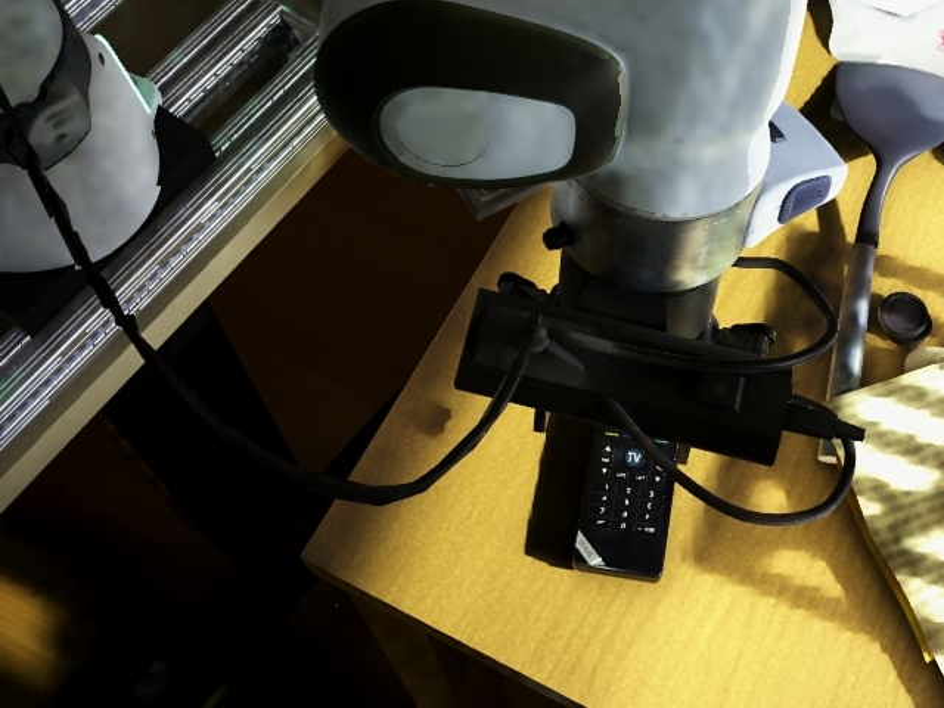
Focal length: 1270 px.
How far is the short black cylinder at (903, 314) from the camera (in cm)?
83.8
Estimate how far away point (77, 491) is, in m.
1.595
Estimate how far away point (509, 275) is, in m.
0.629
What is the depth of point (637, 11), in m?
0.428
